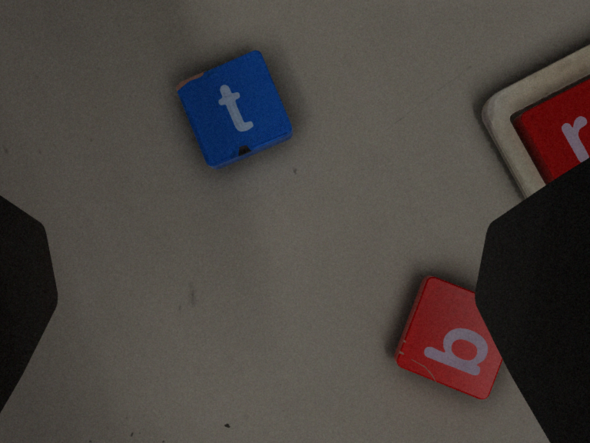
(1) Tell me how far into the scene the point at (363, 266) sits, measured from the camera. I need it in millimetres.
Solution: 219 millimetres
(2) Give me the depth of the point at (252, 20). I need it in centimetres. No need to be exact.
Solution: 23 centimetres
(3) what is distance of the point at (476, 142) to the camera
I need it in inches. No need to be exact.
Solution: 9 inches
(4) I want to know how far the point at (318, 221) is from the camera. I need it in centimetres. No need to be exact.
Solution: 22 centimetres
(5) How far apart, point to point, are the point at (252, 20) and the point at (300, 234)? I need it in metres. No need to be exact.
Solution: 0.08 metres
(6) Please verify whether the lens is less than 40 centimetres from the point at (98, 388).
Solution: yep
